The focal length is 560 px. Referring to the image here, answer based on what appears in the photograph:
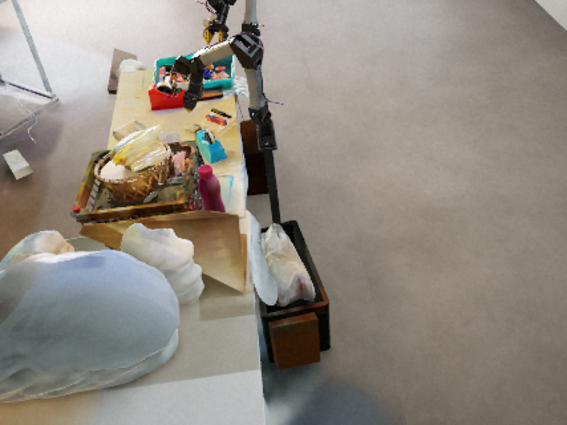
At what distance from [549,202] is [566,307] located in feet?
2.345

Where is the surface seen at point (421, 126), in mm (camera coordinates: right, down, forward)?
(900, -558, 3601)

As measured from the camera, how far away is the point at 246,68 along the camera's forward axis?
7.290 ft

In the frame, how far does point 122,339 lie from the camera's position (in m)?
1.551

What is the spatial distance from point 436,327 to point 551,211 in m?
1.032

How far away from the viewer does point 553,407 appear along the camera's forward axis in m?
2.200

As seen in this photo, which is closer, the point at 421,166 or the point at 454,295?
the point at 454,295

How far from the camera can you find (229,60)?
298.6 centimetres

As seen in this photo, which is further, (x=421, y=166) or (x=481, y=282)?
(x=421, y=166)

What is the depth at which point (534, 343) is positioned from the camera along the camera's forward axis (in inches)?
94.91

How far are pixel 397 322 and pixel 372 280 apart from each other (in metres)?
0.263

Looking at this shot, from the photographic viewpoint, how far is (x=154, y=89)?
2.650 meters

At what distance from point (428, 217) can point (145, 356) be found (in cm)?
186.8

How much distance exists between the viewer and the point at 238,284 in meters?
1.881

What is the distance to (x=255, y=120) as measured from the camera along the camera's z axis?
2.387 m

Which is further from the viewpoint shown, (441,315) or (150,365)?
(441,315)

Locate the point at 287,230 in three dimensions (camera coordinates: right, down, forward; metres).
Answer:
(0.019, 0.084, 2.605)

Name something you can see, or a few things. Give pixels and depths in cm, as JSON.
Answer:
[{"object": "blue tape dispenser", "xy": [217, 149], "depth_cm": 235.5}, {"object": "magenta bottle", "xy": [213, 202], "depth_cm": 203.9}]
